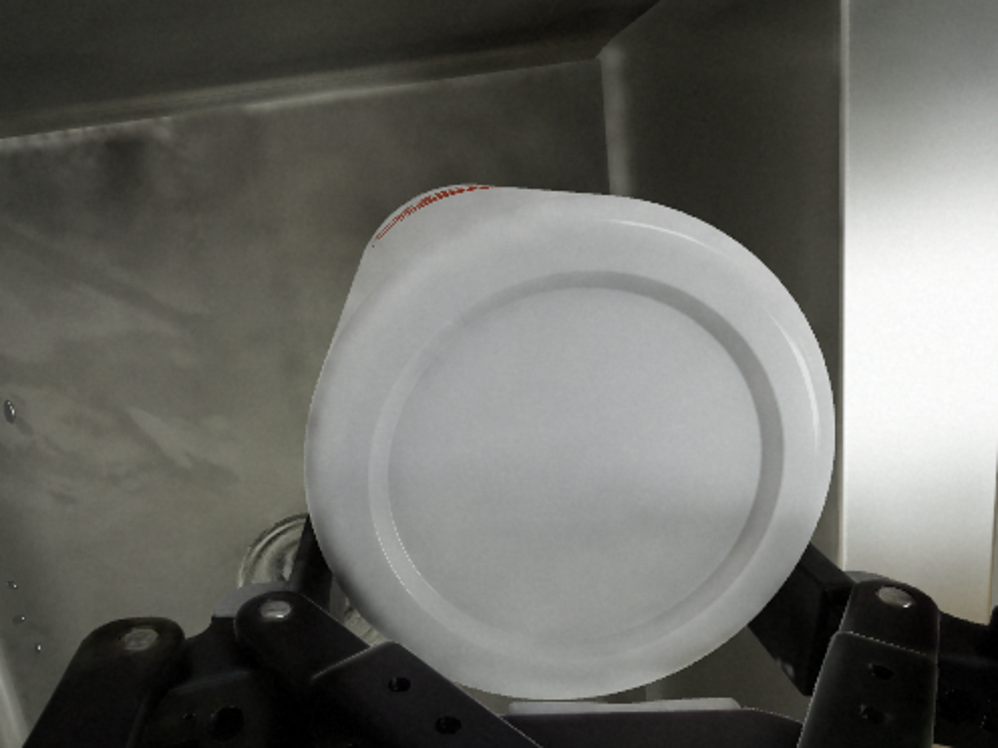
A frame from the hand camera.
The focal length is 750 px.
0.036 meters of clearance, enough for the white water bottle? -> No.
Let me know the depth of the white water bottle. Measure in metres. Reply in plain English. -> 0.120 meters or so.
